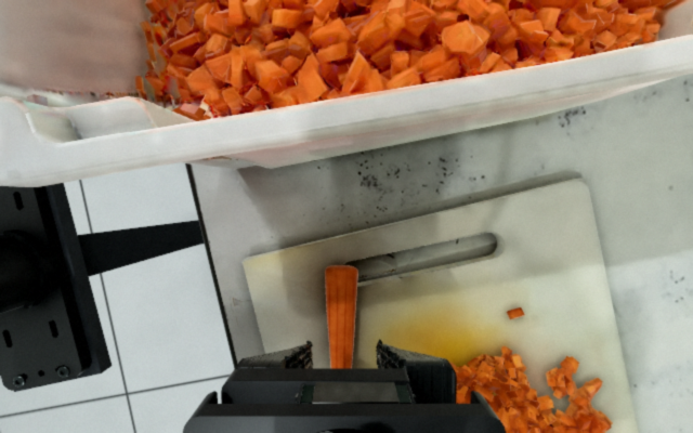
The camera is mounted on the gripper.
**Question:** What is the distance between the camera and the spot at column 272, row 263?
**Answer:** 25.7 cm

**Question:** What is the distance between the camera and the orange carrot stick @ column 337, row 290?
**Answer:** 24.0 cm

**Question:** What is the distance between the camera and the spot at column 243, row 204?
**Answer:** 26.9 cm

